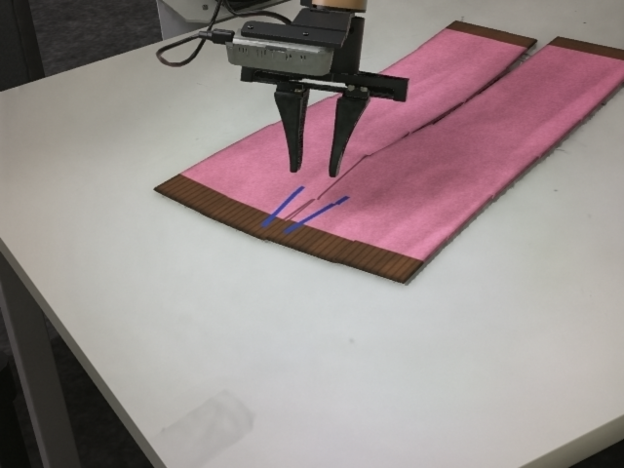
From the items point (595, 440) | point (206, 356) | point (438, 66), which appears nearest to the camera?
point (595, 440)

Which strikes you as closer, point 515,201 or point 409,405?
point 409,405

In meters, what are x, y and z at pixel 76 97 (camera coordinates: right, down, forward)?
(-0.257, -0.150, 1.434)

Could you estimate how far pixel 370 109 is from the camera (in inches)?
52.89

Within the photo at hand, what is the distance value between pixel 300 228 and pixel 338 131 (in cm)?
10.0

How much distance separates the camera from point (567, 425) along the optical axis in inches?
36.98

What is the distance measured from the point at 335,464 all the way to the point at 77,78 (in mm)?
700

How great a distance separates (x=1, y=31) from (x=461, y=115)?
961 mm

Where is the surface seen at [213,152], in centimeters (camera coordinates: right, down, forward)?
(-9.9, -8.1, 130.8)

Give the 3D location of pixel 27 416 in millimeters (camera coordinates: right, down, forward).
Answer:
(-465, 299, 2148)

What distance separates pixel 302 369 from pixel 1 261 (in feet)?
1.904

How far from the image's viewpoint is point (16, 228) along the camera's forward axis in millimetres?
1221

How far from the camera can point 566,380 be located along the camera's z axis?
0.979m

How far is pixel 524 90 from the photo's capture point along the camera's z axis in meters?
1.351

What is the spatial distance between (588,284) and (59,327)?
1.451 feet

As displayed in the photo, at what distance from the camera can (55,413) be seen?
161.6 centimetres

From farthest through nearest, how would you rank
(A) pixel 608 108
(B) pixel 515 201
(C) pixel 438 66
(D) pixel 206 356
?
1. (C) pixel 438 66
2. (A) pixel 608 108
3. (B) pixel 515 201
4. (D) pixel 206 356

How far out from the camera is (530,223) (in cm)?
115.6

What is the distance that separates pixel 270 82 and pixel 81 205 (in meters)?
0.234

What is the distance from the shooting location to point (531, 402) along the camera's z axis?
963 millimetres

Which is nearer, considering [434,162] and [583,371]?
[583,371]

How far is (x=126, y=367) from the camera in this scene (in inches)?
40.83
